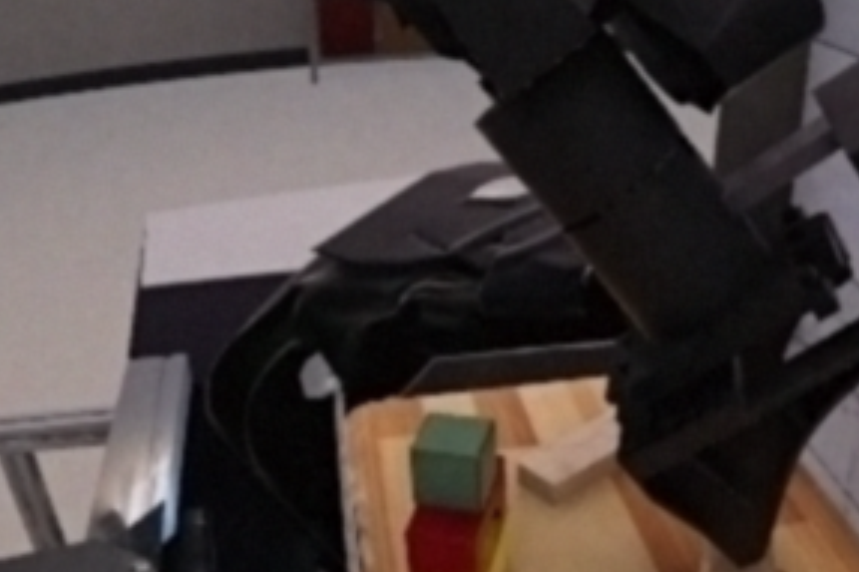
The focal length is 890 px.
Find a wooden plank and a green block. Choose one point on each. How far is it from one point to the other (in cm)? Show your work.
Wooden plank: pixel (597, 459), depth ≈ 46.7 cm
Green block: pixel (438, 468), depth ≈ 34.9 cm
Offset across the image ≈ 7.0 cm
Depth offset = 46.7 - 34.9 = 11.8 cm
Straight-line distance = √(offset across the image² + depth offset²) = √(7.0² + 11.8²) = 13.7 cm
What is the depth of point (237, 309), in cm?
75.8
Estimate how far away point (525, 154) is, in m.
0.289
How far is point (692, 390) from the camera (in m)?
0.321
